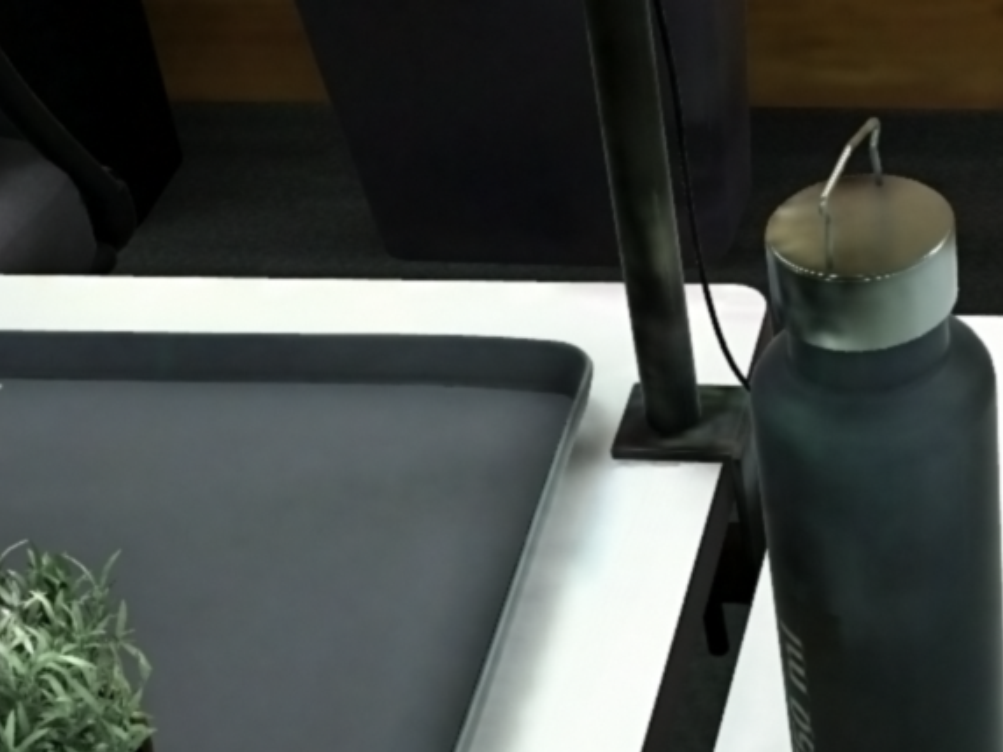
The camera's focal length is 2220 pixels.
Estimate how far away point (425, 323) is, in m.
1.054
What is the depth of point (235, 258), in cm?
254.3
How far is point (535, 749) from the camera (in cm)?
83.2
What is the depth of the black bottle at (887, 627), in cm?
68.1
